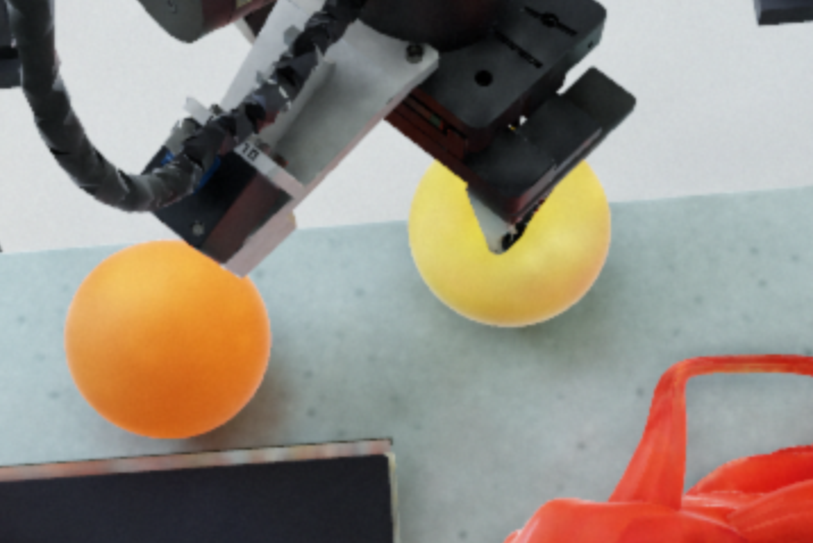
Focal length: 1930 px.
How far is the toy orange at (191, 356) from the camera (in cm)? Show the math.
Actual size ≈ 7.6 cm
Edge pixels: (77, 293), (254, 391)
Size in the image = √((254 − 77)² + (391 − 293)²) = 202 px
Depth = focal length × actual size / size in the image = 1930 × 7.6 / 202 = 72.6 cm
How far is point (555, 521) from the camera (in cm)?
67.7
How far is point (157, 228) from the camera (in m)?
1.709
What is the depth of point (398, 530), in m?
0.744
